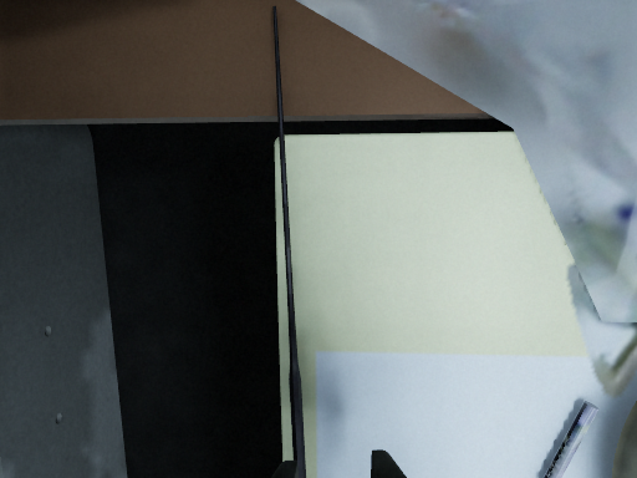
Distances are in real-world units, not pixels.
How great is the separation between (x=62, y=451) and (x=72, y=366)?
0.07 metres

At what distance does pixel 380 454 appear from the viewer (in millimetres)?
100

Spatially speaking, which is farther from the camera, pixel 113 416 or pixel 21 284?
pixel 113 416

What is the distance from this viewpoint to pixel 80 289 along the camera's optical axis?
50.2 centimetres

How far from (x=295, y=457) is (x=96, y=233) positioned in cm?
47.2

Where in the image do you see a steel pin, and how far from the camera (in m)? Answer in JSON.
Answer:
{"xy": [557, 472], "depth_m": 0.118}

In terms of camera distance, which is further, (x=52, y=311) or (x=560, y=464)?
(x=52, y=311)

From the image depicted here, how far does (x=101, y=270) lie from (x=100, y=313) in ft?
0.14

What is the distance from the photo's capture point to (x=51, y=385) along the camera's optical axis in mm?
452

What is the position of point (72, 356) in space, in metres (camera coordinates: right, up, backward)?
(-0.229, -0.109, -0.486)

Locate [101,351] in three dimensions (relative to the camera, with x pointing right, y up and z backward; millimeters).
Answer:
(-224, -116, -539)

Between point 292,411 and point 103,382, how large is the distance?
1.596 feet

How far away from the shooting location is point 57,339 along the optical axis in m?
0.46

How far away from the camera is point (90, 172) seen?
0.53 meters

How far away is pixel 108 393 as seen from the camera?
55.3cm

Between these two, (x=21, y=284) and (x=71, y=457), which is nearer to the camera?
(x=21, y=284)

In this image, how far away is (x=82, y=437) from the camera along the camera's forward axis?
49.9 centimetres

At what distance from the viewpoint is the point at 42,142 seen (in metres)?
0.45
